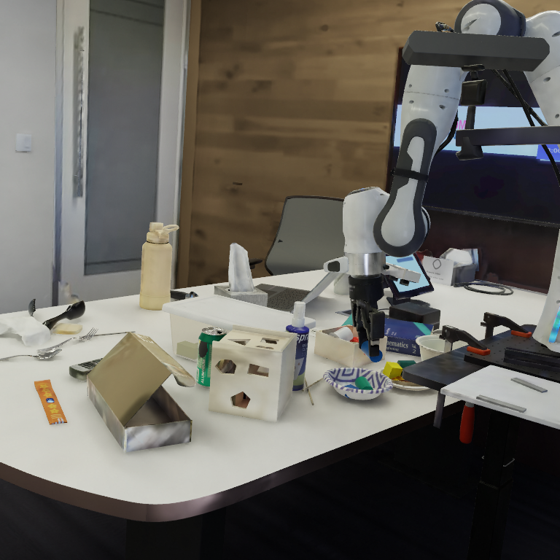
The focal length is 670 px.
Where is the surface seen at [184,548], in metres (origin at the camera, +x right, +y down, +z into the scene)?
(-0.234, 0.655, 1.626)

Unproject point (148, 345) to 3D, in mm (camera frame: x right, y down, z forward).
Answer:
(-251, 124, 1271)

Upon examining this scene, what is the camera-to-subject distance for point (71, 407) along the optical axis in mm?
1269

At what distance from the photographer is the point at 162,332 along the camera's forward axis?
1.803 m

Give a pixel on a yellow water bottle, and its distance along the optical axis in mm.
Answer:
(156, 242), 1988 mm

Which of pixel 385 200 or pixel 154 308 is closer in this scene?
pixel 385 200

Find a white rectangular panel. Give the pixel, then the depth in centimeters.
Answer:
(510,395), 107.5 centimeters

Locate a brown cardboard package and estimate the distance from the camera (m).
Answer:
(114,386), 1.216 m

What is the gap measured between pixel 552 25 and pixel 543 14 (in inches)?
1.18

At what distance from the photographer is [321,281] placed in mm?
2031

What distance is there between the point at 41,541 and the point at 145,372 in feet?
4.022

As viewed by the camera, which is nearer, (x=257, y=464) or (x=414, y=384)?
(x=257, y=464)

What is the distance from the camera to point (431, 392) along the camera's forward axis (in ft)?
4.965

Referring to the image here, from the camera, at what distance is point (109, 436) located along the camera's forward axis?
3.811 ft

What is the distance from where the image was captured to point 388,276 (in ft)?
7.358

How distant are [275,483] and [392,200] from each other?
560 mm

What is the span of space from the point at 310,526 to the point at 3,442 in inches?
56.33

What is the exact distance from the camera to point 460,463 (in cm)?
260.0

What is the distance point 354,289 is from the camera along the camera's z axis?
1.406 metres

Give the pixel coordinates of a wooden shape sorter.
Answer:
(273, 386)
